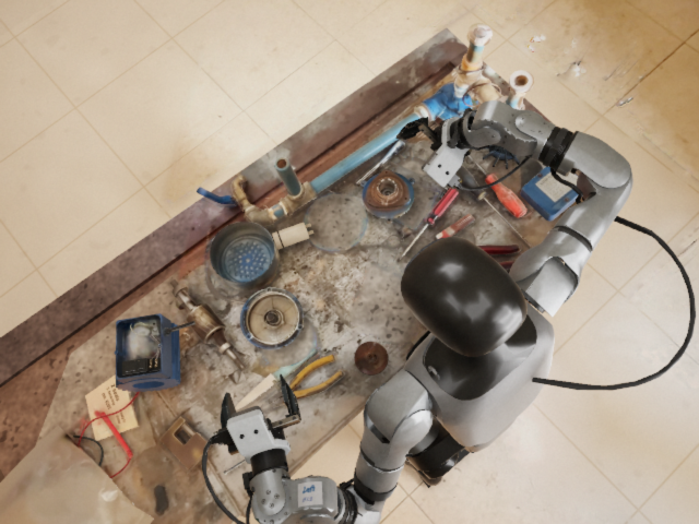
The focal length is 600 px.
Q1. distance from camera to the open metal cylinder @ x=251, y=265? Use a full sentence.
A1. Seen from the camera, the open metal cylinder @ x=251, y=265 lies at a depth of 1154 mm.

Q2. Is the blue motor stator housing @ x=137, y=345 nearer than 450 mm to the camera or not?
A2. No.

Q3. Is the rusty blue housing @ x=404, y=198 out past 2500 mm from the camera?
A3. No.

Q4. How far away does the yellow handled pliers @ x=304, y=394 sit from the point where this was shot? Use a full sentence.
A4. The camera is separated from the yellow handled pliers @ x=304, y=394 by 1041 mm.

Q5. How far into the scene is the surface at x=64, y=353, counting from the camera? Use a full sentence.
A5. The picture puts the surface at x=64, y=353 at a depth of 1130 mm.

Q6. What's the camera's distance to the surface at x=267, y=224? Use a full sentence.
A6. The picture puts the surface at x=267, y=224 at a depth of 1148 mm.

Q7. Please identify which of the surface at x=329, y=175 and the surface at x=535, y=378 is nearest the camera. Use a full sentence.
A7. Between the surface at x=329, y=175 and the surface at x=535, y=378, the one that comes first in depth is the surface at x=535, y=378.

